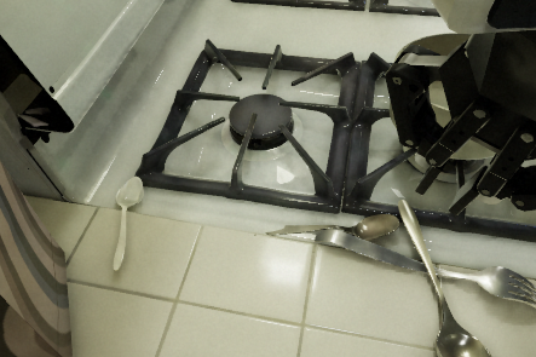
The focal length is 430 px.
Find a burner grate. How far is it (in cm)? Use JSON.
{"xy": [179, 109], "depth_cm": 55.0}
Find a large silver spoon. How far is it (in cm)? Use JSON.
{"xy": [460, 345], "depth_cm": 34.7}
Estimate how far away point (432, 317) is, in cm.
36.4
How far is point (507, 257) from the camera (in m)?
0.404
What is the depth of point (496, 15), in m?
0.123
